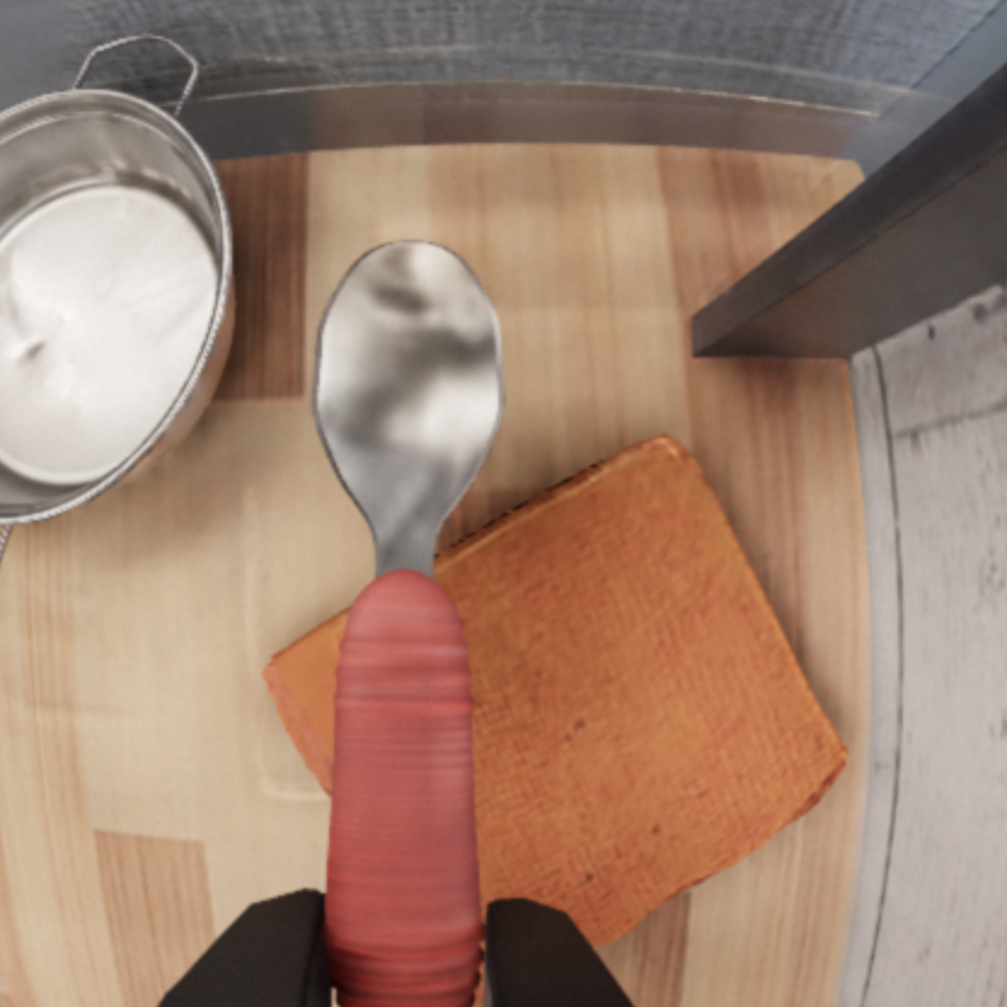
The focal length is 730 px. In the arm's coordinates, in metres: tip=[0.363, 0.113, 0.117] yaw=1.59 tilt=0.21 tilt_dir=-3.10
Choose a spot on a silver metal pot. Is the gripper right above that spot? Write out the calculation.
Silver metal pot: at (20, 332)
Where the gripper would land: (414, 831)
Offset right in the image ≈ -0.106 m
Offset up in the image ≈ 0.118 m
Image right, in the arm's axes = (cos(yaw), sin(yaw)) = (cos(1.59), sin(1.59)) = (-0.019, 1.000)
Image up, in the arm's axes = (-sin(yaw), cos(yaw)) = (-1.000, -0.019)
Move = offset right × image right + offset up × image up = -0.106 × (-0.019, 1.000) + 0.118 × (-1.000, -0.019) = (-0.116, -0.108) m
Goal = tip + move = (0.363, 0.113) + (-0.116, -0.108) = (0.247, 0.005) m
Length of the move = √((-0.116)² + (-0.108)²) = 0.158 m
Lined up (within 0.02 m)? 0.158 ≥ 0.02, so no
